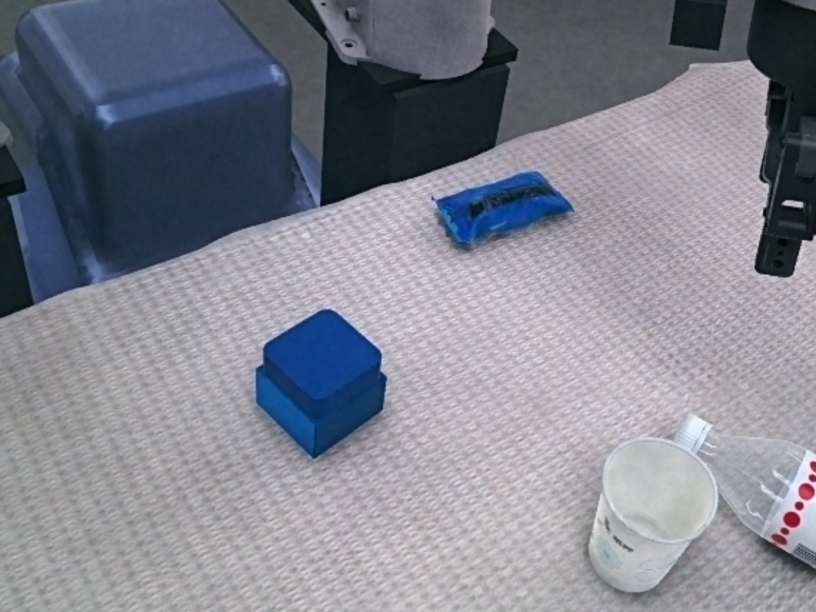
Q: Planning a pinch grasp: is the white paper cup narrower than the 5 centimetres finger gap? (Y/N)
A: N.
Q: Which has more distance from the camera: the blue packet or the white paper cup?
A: The blue packet.
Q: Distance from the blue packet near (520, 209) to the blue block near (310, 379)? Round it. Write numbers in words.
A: Twenty-seven centimetres.
